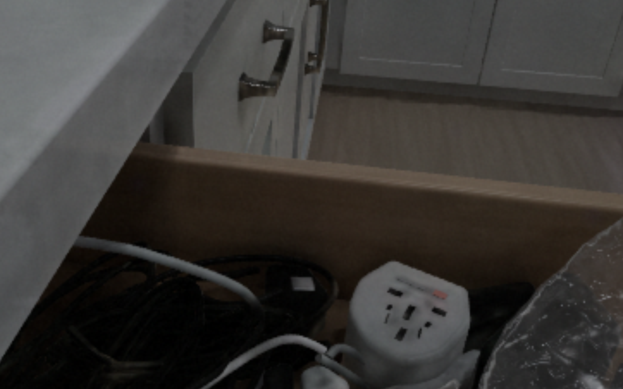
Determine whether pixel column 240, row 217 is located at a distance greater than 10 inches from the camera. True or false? true
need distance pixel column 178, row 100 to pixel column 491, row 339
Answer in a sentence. The segment joining pixel column 178, row 100 and pixel column 491, row 339 has a length of 8.4 inches.
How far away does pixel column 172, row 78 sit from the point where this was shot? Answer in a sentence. The camera is separated from pixel column 172, row 78 by 11.1 inches.
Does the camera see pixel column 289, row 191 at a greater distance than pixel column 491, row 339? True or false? true
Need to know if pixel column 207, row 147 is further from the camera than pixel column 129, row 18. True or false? true
